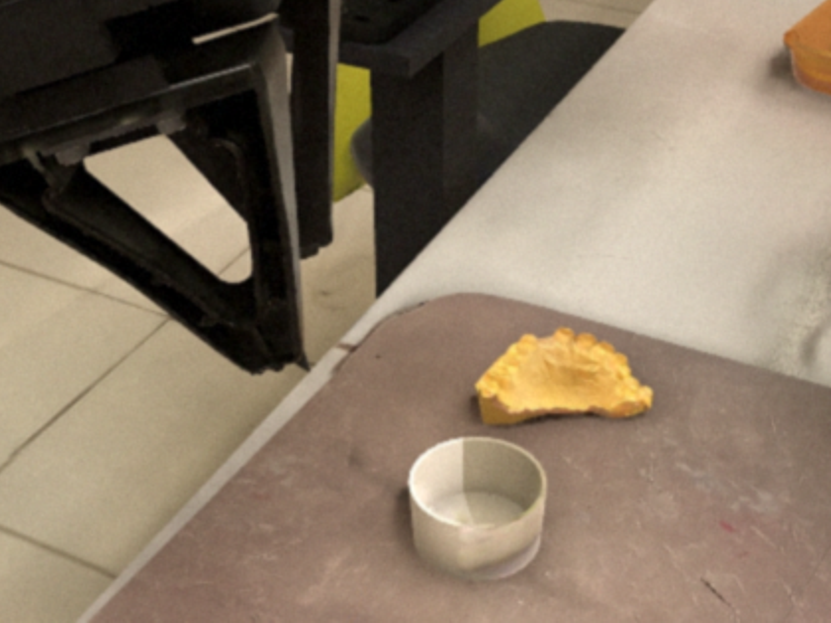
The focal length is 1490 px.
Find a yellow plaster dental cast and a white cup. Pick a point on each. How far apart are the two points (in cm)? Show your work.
Yellow plaster dental cast: pixel (564, 372), depth: about 56.1 cm
White cup: pixel (475, 497), depth: about 51.2 cm
Difference across the image: about 5.2 cm
Depth difference = 56.1 - 51.2 = 4.9 cm
Distance = sqrt(difference across the image^2 + depth difference^2) = sqrt(5.2^2 + 4.9^2) = 7.1 cm
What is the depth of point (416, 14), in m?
0.84
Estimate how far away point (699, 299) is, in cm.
62.3
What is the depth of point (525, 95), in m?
1.49
